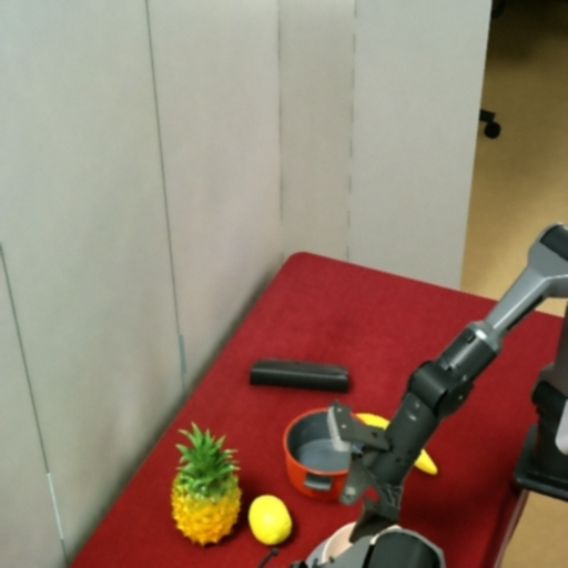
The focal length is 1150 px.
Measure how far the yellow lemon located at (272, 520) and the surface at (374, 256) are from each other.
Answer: about 124 cm
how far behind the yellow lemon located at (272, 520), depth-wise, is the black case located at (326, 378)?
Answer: about 27 cm
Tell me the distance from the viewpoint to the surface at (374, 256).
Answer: about 286 cm
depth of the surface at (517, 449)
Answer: about 191 cm
